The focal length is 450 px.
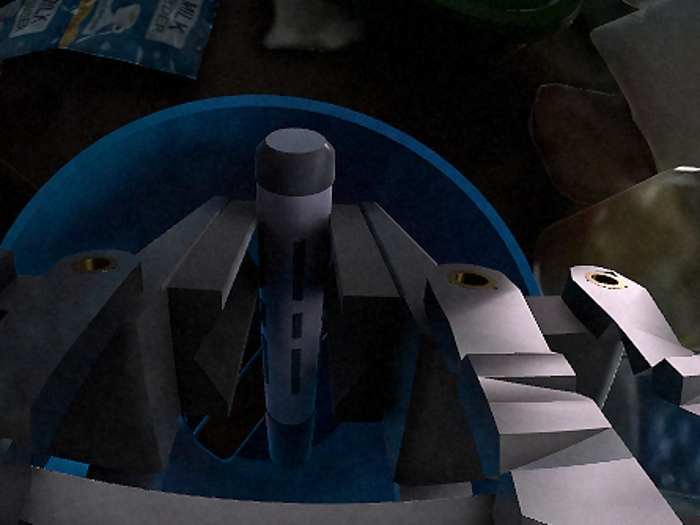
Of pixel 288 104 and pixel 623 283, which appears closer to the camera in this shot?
pixel 623 283

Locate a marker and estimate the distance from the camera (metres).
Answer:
[291, 318], 0.112 metres

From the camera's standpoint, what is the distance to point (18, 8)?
206 millimetres

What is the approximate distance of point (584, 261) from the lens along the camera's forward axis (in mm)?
235

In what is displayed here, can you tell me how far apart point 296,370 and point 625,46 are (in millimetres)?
262

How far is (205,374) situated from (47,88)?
305 millimetres

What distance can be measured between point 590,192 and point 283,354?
0.233m

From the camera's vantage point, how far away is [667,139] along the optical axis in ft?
0.693

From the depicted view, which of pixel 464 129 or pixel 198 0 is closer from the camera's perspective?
pixel 198 0

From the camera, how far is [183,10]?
0.814ft

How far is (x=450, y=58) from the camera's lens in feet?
0.946

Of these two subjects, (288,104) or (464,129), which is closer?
(288,104)

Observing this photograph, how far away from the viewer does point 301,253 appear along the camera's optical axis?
3.86 inches

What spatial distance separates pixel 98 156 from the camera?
8.7 centimetres

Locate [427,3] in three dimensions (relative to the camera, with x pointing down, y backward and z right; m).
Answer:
(-0.147, -0.227, 0.046)

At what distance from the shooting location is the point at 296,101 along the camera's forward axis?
0.319 feet

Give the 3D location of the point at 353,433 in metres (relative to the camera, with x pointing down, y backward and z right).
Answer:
(0.087, -0.220, 0.002)

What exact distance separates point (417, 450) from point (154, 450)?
0.034 metres
